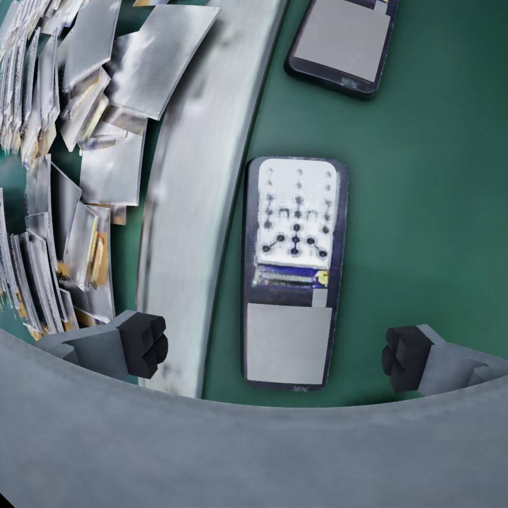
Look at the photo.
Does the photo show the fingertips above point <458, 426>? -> yes
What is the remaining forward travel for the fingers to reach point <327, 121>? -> roughly 53 millimetres
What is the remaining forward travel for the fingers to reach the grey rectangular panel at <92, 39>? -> roughly 29 millimetres
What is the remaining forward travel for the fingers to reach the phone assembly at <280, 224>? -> roughly 43 millimetres
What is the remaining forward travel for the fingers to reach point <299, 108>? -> roughly 54 millimetres
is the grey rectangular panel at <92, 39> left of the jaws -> yes
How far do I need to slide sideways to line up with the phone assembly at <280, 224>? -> right 1 millimetre
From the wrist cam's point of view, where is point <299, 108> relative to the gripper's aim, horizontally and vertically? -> right 11 millimetres / up 96 millimetres
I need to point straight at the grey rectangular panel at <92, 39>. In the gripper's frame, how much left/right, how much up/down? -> left 110 millimetres / up 148 millimetres
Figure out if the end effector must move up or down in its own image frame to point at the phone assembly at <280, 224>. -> up
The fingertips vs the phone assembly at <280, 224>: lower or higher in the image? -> lower
